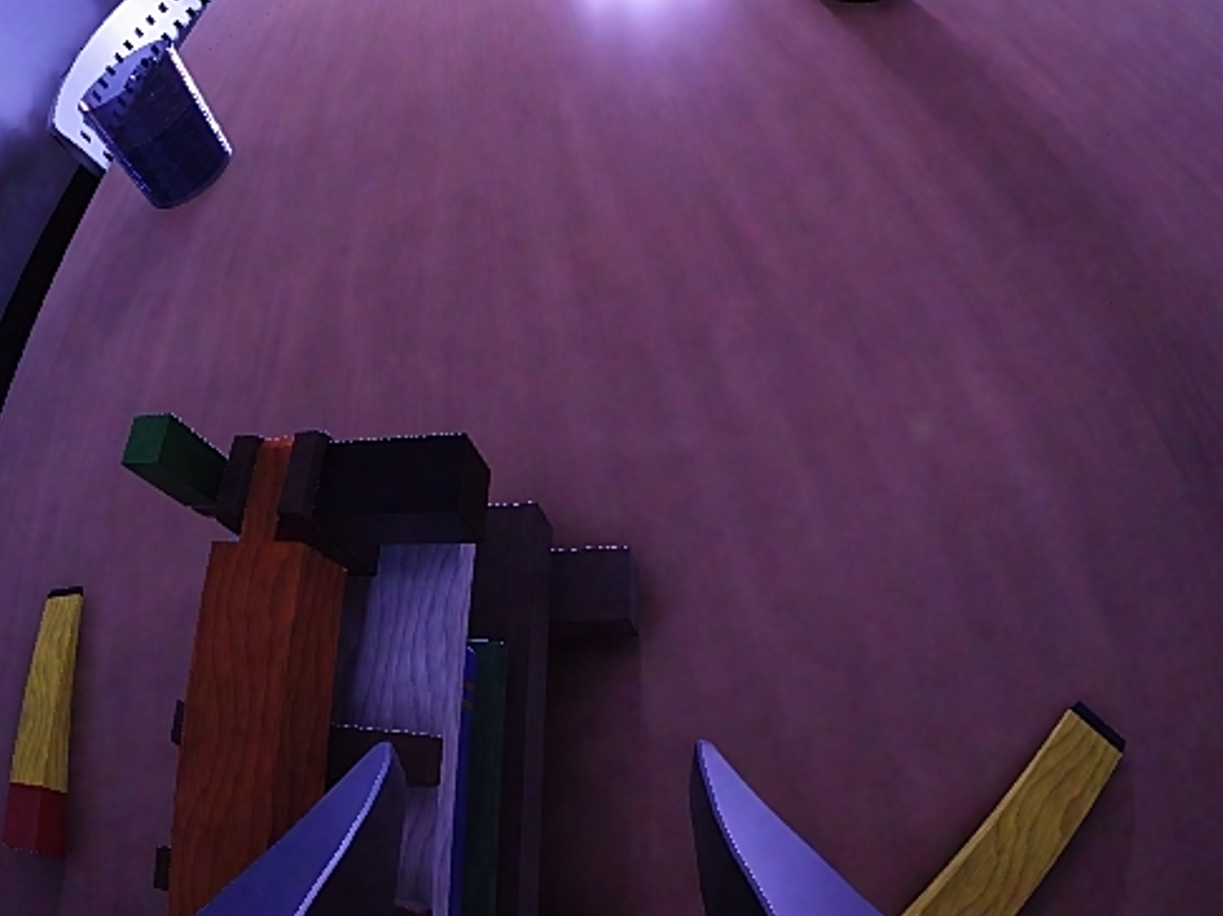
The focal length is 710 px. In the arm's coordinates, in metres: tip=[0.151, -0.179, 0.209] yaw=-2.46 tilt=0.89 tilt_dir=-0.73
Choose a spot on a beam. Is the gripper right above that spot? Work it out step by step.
Beam: at (247, 778)
Going straight down, the gripper lands at: (642, 795)
Gap right in the image ≈ -0.065 m
Gap up in the image ≈ -0.002 m
Image right, in the arm's axes = (cos(yaw), sin(yaw)) = (cos(-2.46), sin(-2.46)) = (-0.777, -0.630)
Image up, in the arm's axes = (-sin(yaw), cos(yaw)) = (0.630, -0.777)
Move = gap right × image right + gap up × image up = -0.065 × (-0.777, -0.630) + (-0.002) × (0.630, -0.777) = (0.049, 0.043) m
Goal = tip + move = (0.151, -0.179) + (0.049, 0.043) = (0.200, -0.136) m
Distance to move = √(0.049² + 0.043²) = 0.065 m
Lined up (within 0.02 m)? 0.065 ≥ 0.02, so no
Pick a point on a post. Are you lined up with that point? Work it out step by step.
Post: at (305, 471)
Going straight down, the gripper lands at: (642, 795)
Gap right in the image ≈ -0.056 m
Gap up in the image ≈ 0.064 m
Image right, in the arm's axes = (cos(yaw), sin(yaw)) = (cos(-2.46), sin(-2.46)) = (-0.777, -0.630)
Image up, in the arm's axes = (-sin(yaw), cos(yaw)) = (0.630, -0.777)
Move = gap right × image right + gap up × image up = -0.056 × (-0.777, -0.630) + 0.064 × (0.630, -0.777) = (0.084, -0.014) m
Goal = tip + move = (0.151, -0.179) + (0.084, -0.014) = (0.235, -0.193) m
Distance to move = √(0.084² + (-0.014)²) = 0.085 m
Lined up (within 0.02 m)? 0.085 ≥ 0.02, so no
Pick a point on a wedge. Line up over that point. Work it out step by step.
Wedge: at (995, 876)
Going straight down, the gripper lands at: (642, 795)
Gap right in the image ≈ 0.103 m
Gap up in the image ≈ -0.041 m
Image right, in the arm's axes = (cos(yaw), sin(yaw)) = (cos(-2.46), sin(-2.46)) = (-0.777, -0.630)
Image up, in the arm's axes = (-sin(yaw), cos(yaw)) = (0.630, -0.777)
Move = gap right × image right + gap up × image up = 0.103 × (-0.777, -0.630) + (-0.041) × (0.630, -0.777) = (-0.106, -0.033) m
Goal = tip + move = (0.151, -0.179) + (-0.106, -0.033) = (0.045, -0.212) m
Distance to move = √((-0.106)² + (-0.033)²) = 0.111 m
Lined up already (within 0.02 m)? 0.111 ≥ 0.02, so no
